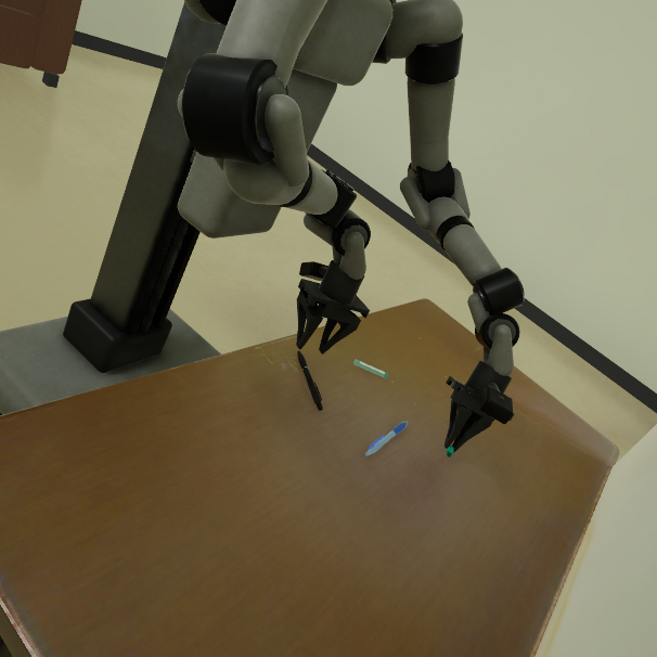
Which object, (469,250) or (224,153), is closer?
(224,153)

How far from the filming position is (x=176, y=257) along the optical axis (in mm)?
1010

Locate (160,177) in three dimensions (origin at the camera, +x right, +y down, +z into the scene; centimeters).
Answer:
(-27.6, -25.0, 91.4)

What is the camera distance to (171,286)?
41.85 inches

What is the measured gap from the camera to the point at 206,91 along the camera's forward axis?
1.495 feet

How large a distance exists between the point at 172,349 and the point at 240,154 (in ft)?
2.66

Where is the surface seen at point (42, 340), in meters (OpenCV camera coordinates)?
(-0.545, 0.024, 1.060)

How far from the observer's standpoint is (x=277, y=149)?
1.641ft

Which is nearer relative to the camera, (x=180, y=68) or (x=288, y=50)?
(x=288, y=50)

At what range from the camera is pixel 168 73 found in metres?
0.86

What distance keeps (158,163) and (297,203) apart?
40.1cm

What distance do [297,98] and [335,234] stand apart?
0.678 feet

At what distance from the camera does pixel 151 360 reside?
3.800 feet

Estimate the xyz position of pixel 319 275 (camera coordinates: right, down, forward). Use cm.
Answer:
(-1.5, -8.6, 90.2)

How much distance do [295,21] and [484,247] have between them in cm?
52.0

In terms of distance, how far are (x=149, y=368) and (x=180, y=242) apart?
29.5 centimetres

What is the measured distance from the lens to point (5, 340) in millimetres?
1017

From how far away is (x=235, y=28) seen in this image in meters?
0.47

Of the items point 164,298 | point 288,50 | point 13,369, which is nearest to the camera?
point 288,50

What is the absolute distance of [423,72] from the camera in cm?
87.5

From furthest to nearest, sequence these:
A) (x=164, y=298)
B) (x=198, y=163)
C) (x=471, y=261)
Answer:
(x=164, y=298)
(x=471, y=261)
(x=198, y=163)

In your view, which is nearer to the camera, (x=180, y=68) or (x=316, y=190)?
(x=316, y=190)

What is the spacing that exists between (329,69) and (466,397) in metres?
0.51
